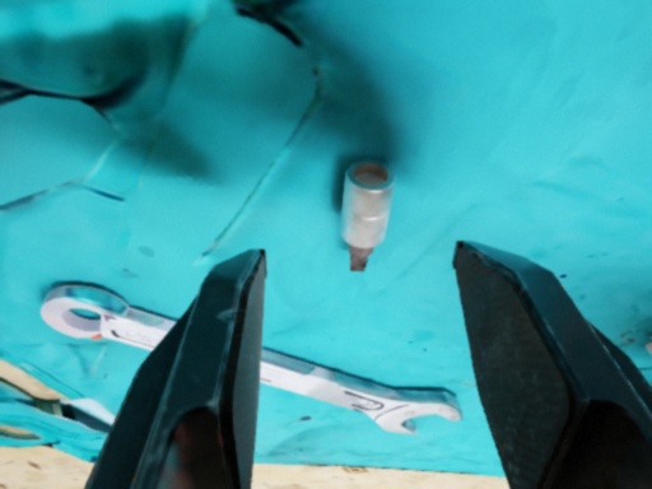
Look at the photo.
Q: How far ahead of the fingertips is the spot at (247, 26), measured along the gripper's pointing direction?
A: 1.3 cm
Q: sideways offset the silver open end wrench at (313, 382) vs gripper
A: left 1.1 cm
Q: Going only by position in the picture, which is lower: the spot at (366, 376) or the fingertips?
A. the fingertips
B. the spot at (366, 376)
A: B. the spot at (366, 376)
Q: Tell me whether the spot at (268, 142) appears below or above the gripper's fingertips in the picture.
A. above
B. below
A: A. above
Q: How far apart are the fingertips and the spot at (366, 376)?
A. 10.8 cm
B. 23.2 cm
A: A. 10.8 cm
